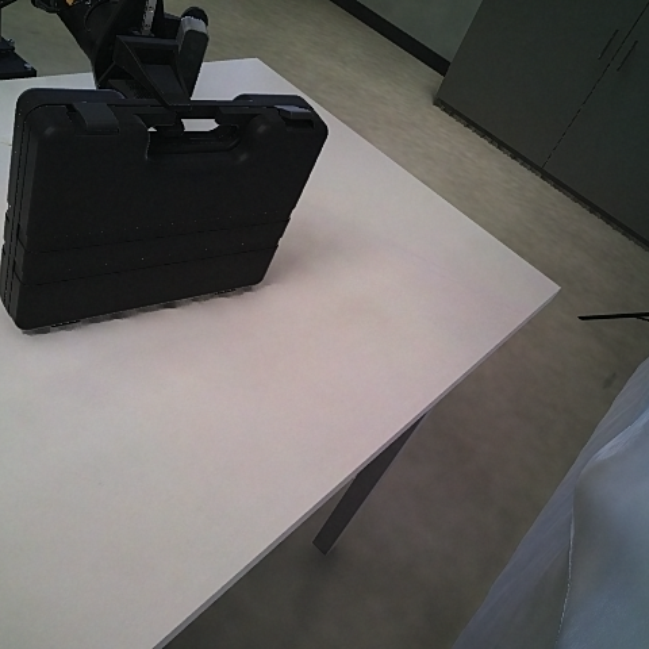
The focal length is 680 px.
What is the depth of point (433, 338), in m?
0.826
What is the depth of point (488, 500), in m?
1.711
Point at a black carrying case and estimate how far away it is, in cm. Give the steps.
Location: (234, 191)
Edges: (8, 207), (290, 215)
Size in the image = sqrt((290 - 8)**2 + (215 - 207)**2) = 282 px
Actual size ~ 26.7 cm
Depth = focal length * actual size / size in the image = 680 * 26.7 / 282 = 64.4 cm
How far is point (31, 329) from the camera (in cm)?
59.9
